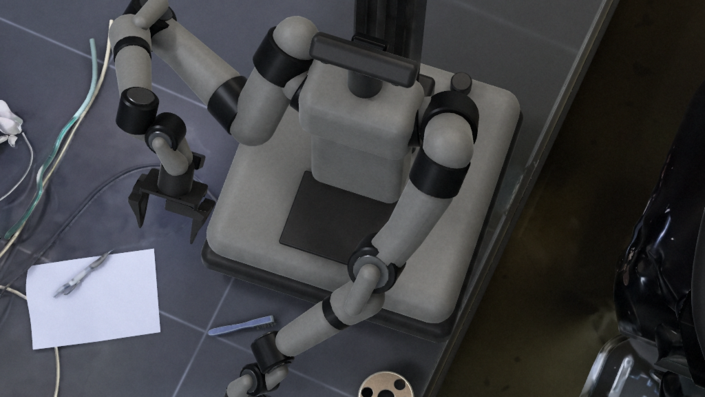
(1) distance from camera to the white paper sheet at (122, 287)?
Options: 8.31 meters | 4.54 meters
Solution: 4.54 meters
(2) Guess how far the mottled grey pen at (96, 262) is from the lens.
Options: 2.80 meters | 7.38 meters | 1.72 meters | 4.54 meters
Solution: 4.54 meters
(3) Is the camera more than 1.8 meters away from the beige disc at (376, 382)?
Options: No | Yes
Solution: Yes
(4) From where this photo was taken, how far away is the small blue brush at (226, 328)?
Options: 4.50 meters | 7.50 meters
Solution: 4.50 meters
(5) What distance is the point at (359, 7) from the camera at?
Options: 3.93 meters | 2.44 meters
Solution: 3.93 meters
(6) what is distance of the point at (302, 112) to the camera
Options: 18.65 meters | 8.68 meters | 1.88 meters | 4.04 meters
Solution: 4.04 meters
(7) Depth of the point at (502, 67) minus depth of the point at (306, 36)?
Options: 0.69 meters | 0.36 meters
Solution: 0.69 meters
